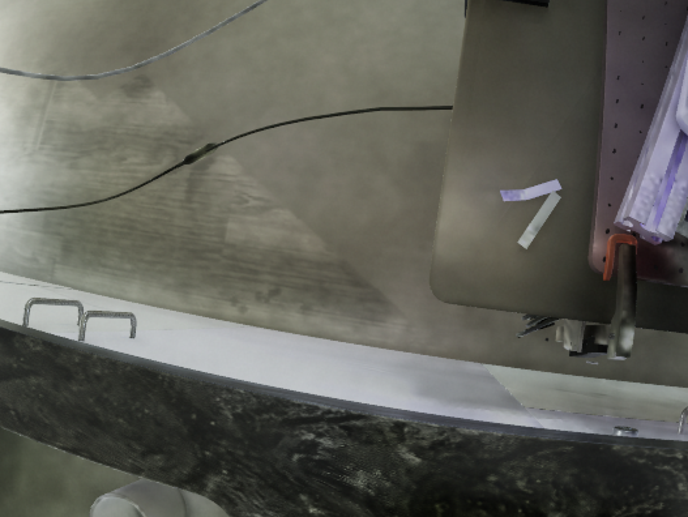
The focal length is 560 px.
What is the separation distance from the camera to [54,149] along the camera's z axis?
143.3cm

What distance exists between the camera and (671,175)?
414 millimetres

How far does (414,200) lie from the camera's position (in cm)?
125.0

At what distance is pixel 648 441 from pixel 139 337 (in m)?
0.542

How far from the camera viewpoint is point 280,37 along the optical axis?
1.352 metres

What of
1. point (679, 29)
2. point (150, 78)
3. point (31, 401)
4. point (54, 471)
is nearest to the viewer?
point (31, 401)

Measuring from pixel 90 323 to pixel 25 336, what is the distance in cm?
25.9

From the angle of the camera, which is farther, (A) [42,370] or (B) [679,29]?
(B) [679,29]

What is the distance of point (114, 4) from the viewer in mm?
1458

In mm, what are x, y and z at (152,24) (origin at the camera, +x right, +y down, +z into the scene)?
(-556, -648, 1424)

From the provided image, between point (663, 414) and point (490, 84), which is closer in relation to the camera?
point (490, 84)

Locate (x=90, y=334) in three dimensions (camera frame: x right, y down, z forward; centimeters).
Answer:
(-27.7, 8.0, 56.5)

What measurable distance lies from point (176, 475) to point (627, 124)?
0.484 m

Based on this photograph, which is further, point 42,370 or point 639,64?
point 639,64

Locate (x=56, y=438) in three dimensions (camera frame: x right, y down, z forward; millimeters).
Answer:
(-241, 143, 406)

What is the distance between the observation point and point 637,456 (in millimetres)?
333

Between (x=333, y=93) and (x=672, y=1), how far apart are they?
36.73 inches

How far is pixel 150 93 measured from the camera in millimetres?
1396

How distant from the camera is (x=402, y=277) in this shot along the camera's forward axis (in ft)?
4.057

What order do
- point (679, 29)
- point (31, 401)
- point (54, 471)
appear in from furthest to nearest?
point (54, 471)
point (679, 29)
point (31, 401)

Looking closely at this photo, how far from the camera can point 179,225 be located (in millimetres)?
1338

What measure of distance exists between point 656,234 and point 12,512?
2.550 feet

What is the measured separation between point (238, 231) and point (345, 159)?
0.992ft
